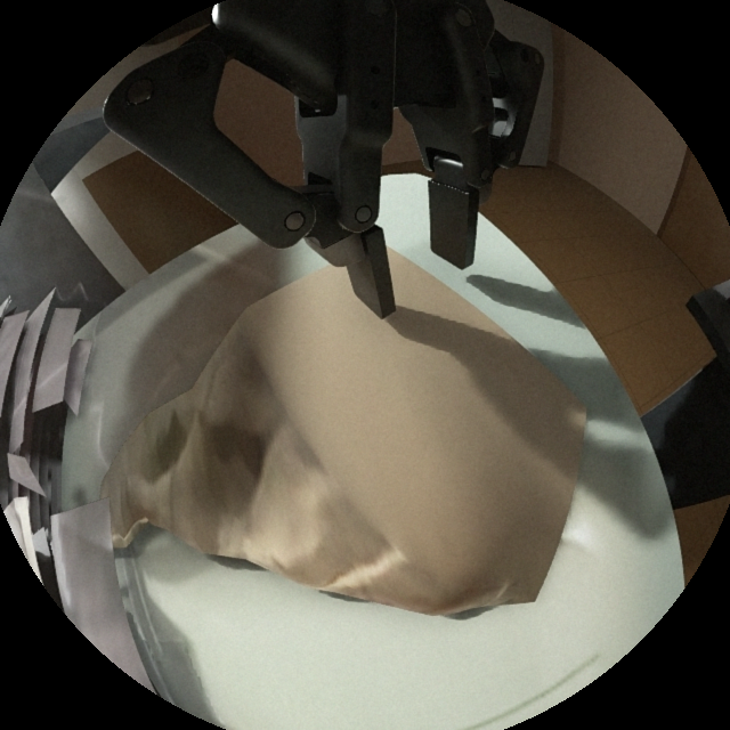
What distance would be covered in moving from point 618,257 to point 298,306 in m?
2.006

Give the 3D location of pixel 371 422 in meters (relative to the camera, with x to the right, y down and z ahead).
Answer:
(0.002, 0.019, 0.086)

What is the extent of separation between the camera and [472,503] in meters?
0.066

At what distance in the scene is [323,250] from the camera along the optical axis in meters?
0.070

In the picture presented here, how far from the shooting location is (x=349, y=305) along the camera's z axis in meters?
0.120

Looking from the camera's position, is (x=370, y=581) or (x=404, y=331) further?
(x=404, y=331)

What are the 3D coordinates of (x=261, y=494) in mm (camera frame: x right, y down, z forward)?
(-35, 43, 79)

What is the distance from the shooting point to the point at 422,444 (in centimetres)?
7.9

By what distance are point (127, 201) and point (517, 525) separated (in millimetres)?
1184

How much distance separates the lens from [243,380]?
0.108 m

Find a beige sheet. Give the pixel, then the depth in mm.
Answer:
(284,449), 86 mm

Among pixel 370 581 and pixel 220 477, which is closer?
pixel 370 581

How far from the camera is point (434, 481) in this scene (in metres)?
0.072

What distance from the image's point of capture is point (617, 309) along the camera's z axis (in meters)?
0.891

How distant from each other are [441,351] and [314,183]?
0.243ft

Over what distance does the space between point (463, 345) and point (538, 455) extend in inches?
1.97

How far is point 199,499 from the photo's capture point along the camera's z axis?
0.081 metres

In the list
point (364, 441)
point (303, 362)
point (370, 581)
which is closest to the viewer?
point (370, 581)
